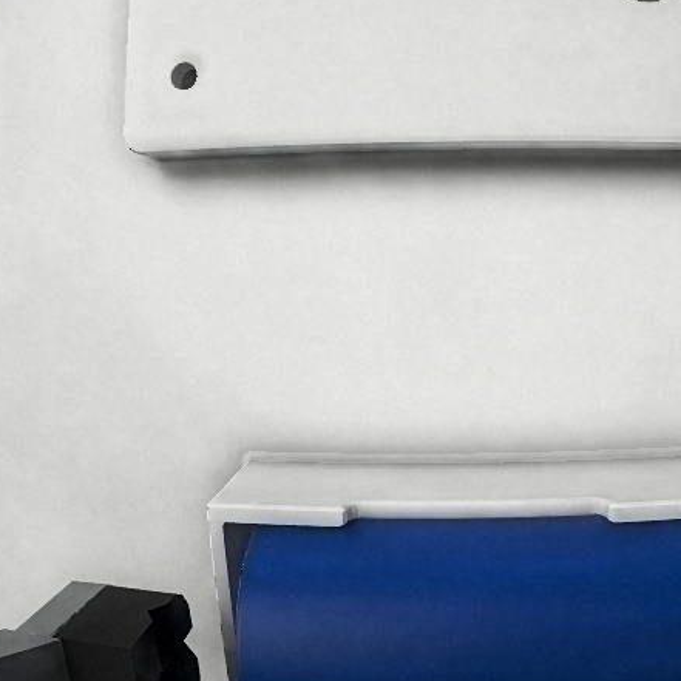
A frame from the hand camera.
The camera is separated from point 144,620 by 82 mm.
Measured from the camera, point 308,39 is 96 mm away.
The depth of point 572,380 is 104 mm.
